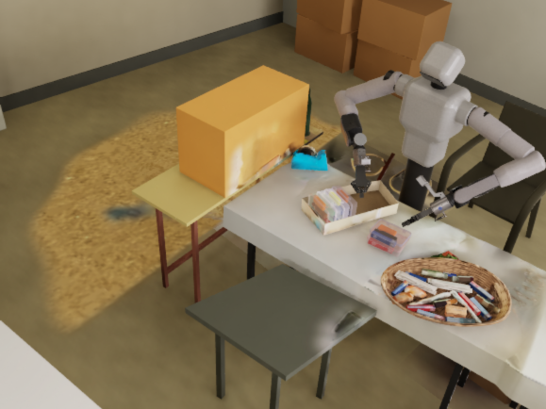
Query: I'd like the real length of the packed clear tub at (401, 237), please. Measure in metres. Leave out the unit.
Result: 0.16
